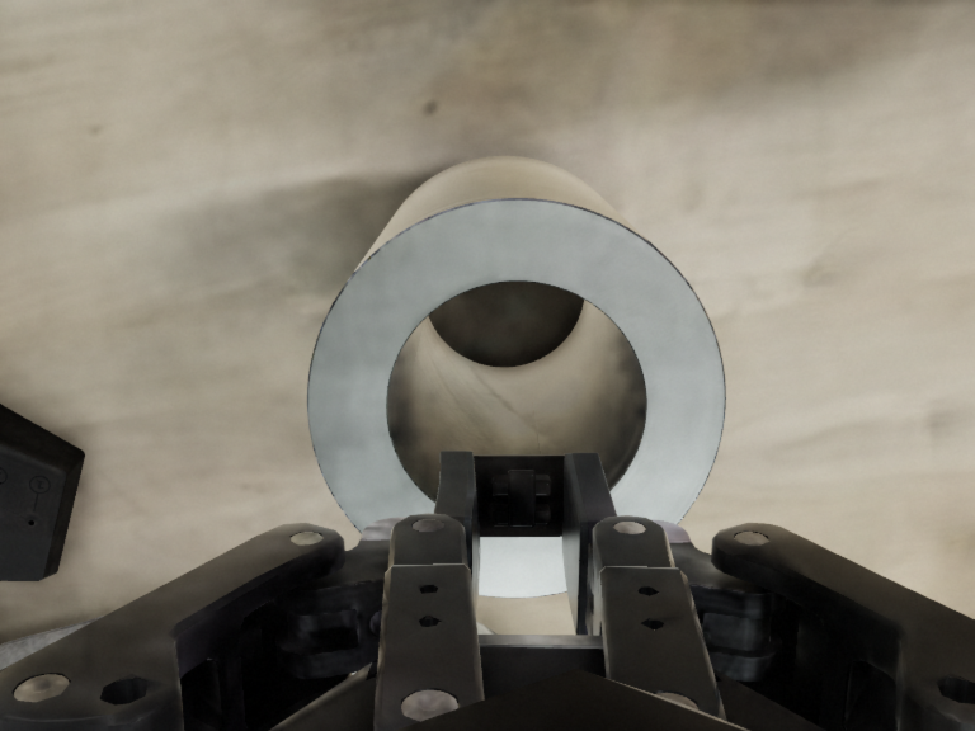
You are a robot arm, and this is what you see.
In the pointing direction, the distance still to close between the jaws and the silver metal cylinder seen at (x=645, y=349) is 4cm.
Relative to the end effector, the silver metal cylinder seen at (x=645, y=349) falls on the right.
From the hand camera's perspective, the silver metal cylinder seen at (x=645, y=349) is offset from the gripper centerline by 2cm up.
